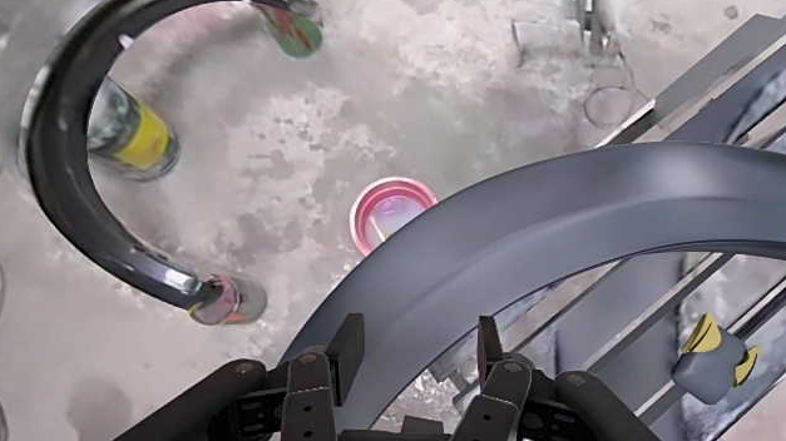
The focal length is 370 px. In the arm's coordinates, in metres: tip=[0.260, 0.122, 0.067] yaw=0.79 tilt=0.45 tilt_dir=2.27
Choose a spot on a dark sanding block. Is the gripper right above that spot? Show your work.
Dark sanding block: pixel (712, 371)
Spot straight below the gripper: (426, 323)
Error right in the picture ≈ 0.287 m
Error up in the picture ≈ -0.038 m
Picture right, in the arm's axes = (cos(yaw), sin(yaw)) = (cos(0.79), sin(0.79)) = (0.704, 0.710)
Picture up, in the arm's axes = (-sin(yaw), cos(yaw)) = (-0.710, 0.704)
Move = error right × picture right + error up × picture up = 0.287 × (0.704, 0.710) + (-0.038) × (-0.710, 0.704) = (0.229, 0.177) m
Target = tip + move = (0.260, 0.122) + (0.229, 0.177) = (0.489, 0.299) m
Length of the move = √(0.229² + 0.177²) = 0.289 m
Lined up (within 0.02 m)? 0.289 ≥ 0.02, so no
